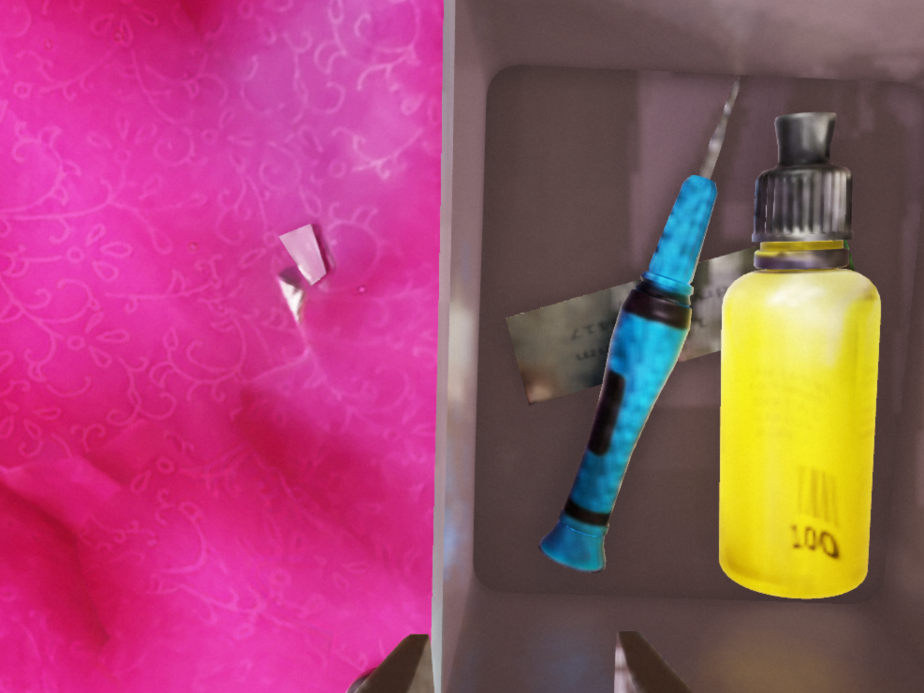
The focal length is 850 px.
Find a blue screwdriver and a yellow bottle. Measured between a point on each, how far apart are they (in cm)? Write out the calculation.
Blue screwdriver: at (664, 332), depth ≈ 19.4 cm
Yellow bottle: at (823, 361), depth ≈ 17.8 cm
Offset across the image ≈ 3.2 cm
Depth offset = 19.4 - 17.8 = 1.6 cm
Distance = √(offset across the image² + depth offset²) = √(3.2² + 1.6²) = 3.6 cm
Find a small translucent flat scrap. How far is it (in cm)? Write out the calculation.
Pixel: (300, 238)
Edge pixels: (294, 229), (316, 282)
Apparent span = √((316 - 294)² + (282 - 229)²) = 57 px
Real span ≈ 1.4 cm
Depth = focal length · real span / apparent span = 850 · 1.4 / 57 = 20.9 cm
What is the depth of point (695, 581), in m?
0.226
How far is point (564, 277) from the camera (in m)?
0.214
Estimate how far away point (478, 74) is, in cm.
18.5
